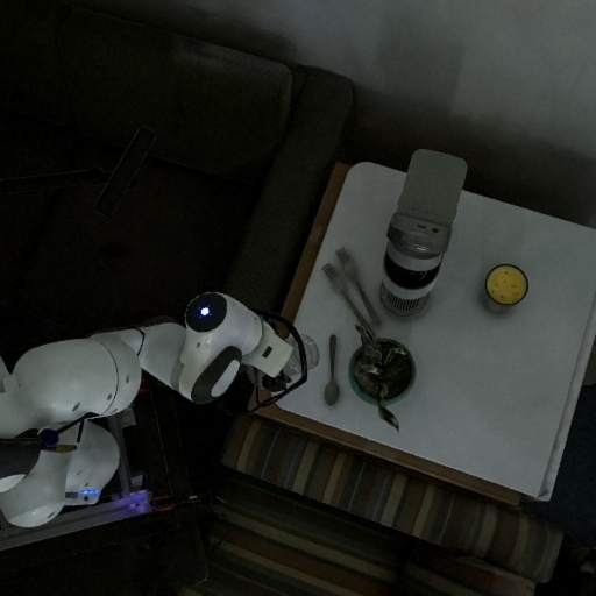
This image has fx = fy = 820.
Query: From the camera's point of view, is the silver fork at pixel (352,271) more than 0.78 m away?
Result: Yes.
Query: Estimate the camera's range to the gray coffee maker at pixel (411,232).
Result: 1.51 m.
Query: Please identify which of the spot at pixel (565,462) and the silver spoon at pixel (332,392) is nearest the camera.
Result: The silver spoon at pixel (332,392).
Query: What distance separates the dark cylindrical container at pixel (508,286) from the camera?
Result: 1.71 m.
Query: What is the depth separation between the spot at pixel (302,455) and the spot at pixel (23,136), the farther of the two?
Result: 0.43 m.
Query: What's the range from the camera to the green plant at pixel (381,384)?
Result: 1.63 m.
